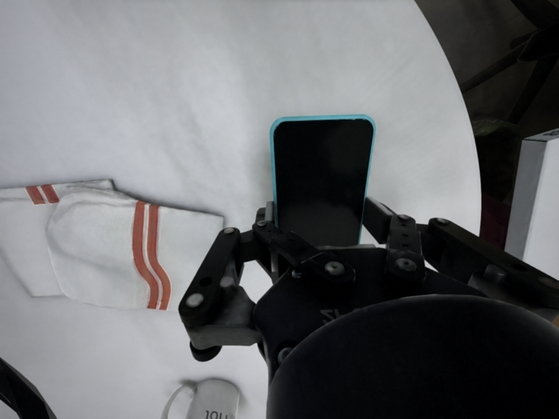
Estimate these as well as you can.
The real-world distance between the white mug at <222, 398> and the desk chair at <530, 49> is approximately 35.9 in.
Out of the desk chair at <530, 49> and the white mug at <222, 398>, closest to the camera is the white mug.
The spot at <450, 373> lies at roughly 1.2 in from the camera.
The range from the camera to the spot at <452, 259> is 4.1 in.
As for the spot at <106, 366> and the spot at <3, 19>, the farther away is the spot at <106, 366>.
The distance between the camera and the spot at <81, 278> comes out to 8.8 in.
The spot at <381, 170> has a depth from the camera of 8.8 in.
